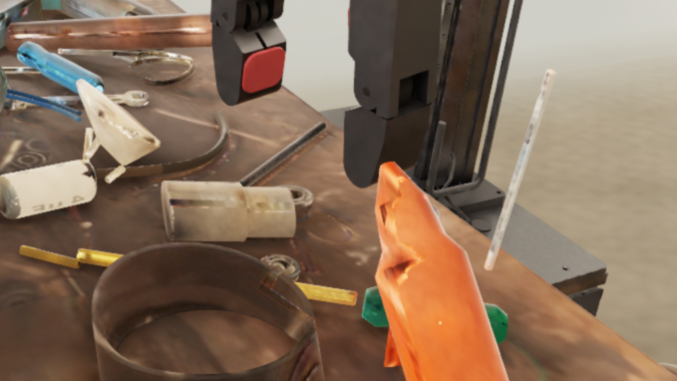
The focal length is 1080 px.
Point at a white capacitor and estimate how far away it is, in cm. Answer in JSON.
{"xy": [27, 198], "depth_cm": 67.2}
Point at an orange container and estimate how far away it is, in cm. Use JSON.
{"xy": [414, 274], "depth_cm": 52.7}
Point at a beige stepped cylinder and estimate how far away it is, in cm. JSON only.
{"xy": [201, 218], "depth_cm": 66.6}
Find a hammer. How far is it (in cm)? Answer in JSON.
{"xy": [24, 17], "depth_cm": 94.6}
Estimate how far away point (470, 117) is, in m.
1.43
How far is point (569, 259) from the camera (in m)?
1.36
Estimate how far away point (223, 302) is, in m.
0.62
